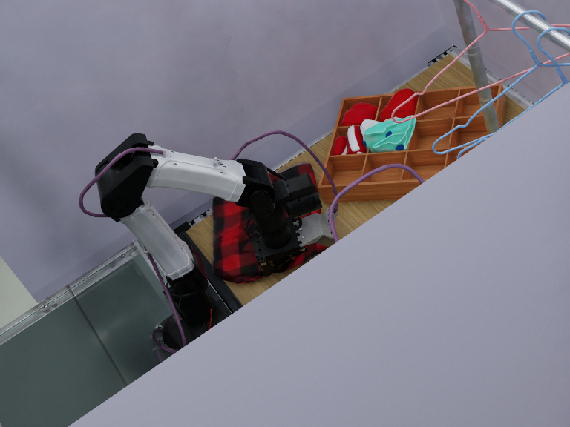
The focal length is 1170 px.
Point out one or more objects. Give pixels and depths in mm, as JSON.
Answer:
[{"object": "blue hanger", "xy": [537, 65], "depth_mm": 1765}, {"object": "pink hanger", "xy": [479, 37], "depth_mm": 1871}]

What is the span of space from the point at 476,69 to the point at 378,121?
0.467 metres

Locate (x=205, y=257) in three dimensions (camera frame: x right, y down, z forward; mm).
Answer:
(-163, 90, 2388)

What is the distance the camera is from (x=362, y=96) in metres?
2.484

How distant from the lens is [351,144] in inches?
94.08

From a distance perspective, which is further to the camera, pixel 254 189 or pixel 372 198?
pixel 372 198

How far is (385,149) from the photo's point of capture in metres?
2.347

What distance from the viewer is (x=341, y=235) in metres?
2.303

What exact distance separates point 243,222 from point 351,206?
23.1cm

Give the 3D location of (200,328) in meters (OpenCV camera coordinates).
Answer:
(-0.163, 0.222, 2.241)

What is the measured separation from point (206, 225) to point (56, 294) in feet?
1.141

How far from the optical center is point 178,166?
1.994 metres

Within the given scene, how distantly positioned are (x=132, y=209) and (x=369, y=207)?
540 millimetres

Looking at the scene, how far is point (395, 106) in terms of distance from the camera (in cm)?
241.2

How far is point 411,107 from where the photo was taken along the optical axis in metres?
2.404

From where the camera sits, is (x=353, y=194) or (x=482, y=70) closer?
(x=482, y=70)

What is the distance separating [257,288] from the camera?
7.489ft
